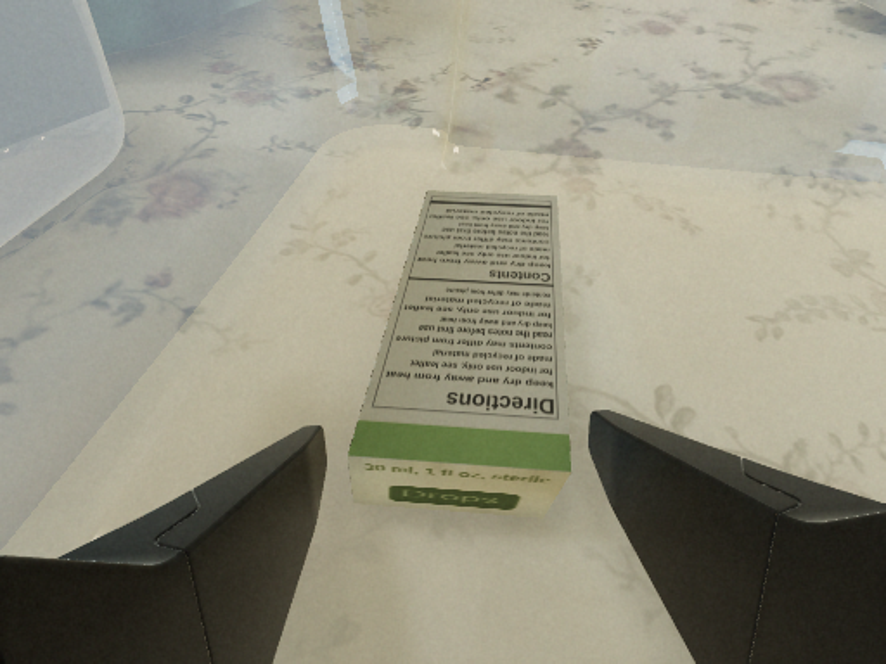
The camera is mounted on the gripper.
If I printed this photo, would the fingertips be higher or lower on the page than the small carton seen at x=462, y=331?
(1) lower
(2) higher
(1)
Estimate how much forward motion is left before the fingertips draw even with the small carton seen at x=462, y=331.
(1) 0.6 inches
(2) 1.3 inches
(1)
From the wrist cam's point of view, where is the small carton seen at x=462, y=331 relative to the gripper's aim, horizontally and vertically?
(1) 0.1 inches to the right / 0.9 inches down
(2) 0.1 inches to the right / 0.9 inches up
(2)
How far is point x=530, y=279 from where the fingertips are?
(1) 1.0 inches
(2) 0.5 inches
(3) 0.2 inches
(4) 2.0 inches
(4)
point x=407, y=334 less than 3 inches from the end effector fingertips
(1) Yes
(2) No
(1)
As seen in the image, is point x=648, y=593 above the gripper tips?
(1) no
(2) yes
(1)
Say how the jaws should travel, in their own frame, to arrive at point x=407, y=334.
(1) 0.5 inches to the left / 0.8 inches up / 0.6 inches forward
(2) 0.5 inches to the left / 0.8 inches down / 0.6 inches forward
(1)
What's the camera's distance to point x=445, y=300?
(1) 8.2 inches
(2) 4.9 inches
(2)
